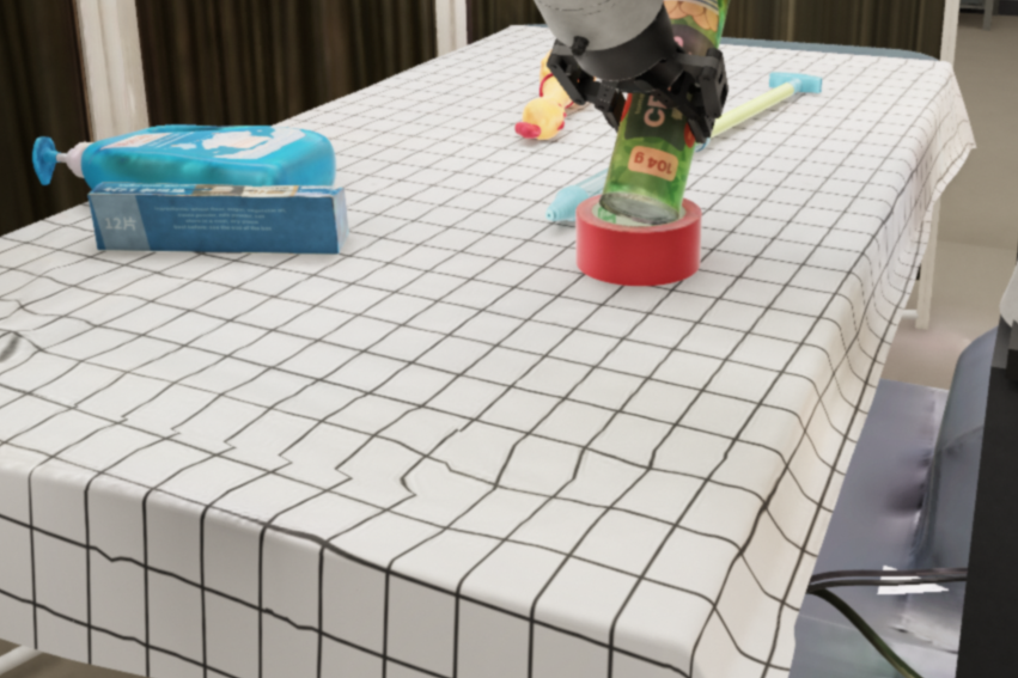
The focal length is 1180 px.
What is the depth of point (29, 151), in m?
1.302
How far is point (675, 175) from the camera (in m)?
0.916
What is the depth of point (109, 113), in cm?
136.3
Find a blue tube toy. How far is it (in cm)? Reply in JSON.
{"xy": [748, 110], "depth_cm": 135.7}
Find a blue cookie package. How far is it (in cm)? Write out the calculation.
Location: (269, 231)
Edges: (91, 216), (347, 221)
Apparent size = √((347 - 91)² + (221 - 216)²) = 256 px
Real size ≈ 21.0 cm
Distance from the camera = focal length × real size / apparent size = 1180 × 21.0 / 256 = 96.8 cm
